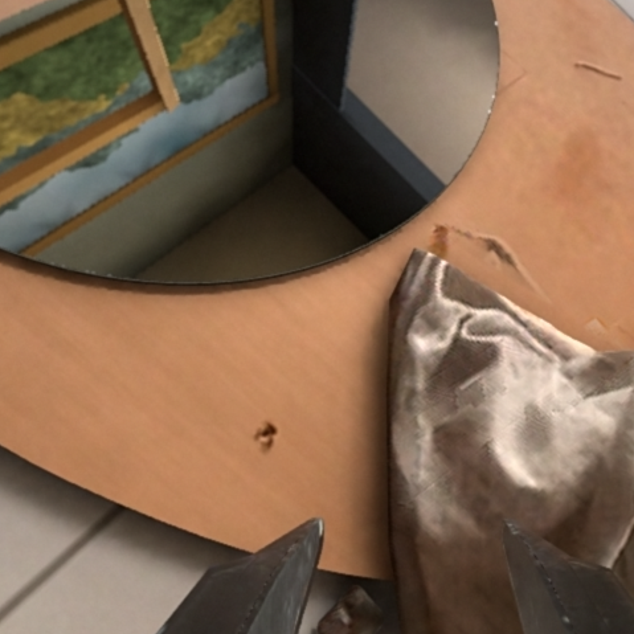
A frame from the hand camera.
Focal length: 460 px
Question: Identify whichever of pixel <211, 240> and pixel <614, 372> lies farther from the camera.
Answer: Pixel <211, 240>

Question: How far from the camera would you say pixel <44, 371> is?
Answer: About 7.9 inches

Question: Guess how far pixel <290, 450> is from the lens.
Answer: About 7.6 inches

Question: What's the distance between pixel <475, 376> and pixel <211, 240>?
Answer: About 5.0 inches

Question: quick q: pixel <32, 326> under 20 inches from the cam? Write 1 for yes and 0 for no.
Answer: 1

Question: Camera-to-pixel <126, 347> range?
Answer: About 8.0 inches

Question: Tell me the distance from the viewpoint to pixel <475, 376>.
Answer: About 7.1 inches

